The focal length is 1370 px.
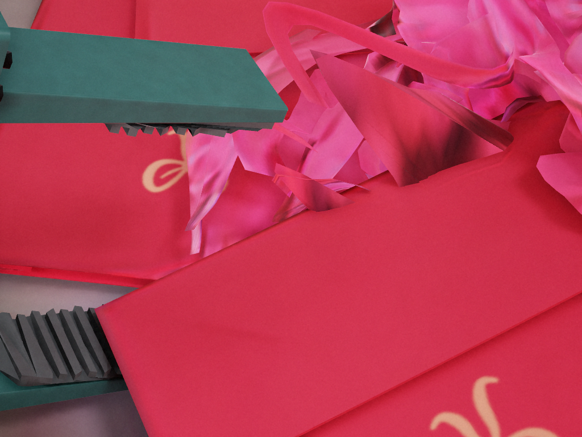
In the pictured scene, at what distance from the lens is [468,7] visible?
15.65 inches

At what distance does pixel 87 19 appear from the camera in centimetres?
46.6

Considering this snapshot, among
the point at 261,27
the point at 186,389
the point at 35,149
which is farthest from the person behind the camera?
the point at 261,27

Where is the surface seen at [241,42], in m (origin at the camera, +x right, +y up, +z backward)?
(-0.016, 0.057, -0.447)

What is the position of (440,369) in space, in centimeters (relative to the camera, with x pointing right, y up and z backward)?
(3.6, -3.6, -33.0)

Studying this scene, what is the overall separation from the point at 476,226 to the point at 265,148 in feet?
0.224

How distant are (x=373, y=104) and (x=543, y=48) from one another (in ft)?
0.152

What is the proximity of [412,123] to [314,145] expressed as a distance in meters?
0.041

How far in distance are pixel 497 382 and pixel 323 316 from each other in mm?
48

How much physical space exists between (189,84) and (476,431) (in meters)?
0.103

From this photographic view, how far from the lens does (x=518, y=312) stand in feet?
1.087

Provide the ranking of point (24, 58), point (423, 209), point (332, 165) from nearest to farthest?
point (24, 58) → point (423, 209) → point (332, 165)

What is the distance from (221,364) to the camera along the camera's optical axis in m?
0.342

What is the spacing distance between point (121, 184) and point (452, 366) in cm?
13.1

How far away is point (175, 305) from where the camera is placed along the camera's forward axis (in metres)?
0.360

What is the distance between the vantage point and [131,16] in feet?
1.531

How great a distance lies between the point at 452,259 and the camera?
0.348 metres

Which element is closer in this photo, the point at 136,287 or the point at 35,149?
the point at 136,287

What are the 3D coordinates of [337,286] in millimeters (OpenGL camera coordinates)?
(12, -17, -352)

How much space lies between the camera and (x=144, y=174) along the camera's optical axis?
0.415 m

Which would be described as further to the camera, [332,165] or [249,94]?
[332,165]

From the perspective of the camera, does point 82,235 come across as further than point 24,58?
Yes

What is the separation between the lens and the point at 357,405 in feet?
1.064
